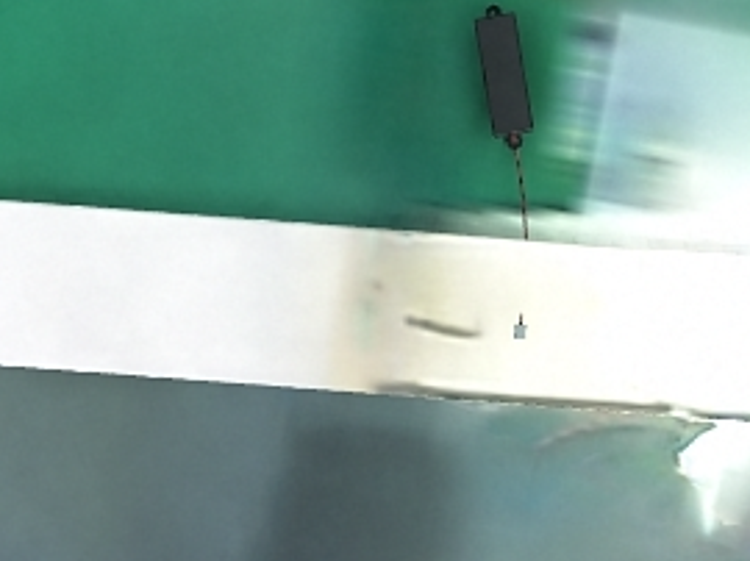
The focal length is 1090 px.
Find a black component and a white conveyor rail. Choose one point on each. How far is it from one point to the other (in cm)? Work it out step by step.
Black component: at (504, 62), depth ≈ 24.3 cm
White conveyor rail: at (684, 342), depth ≈ 25.6 cm
Gap across the image ≈ 7.5 cm
Depth gap = 25.6 − 24.3 = 1.3 cm
Total distance = √(gap across the image² + depth gap²) = √(7.5² + 1.3²) = 7.6 cm
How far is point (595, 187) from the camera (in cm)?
25.7
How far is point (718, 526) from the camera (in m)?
0.266
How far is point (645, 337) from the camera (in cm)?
25.6
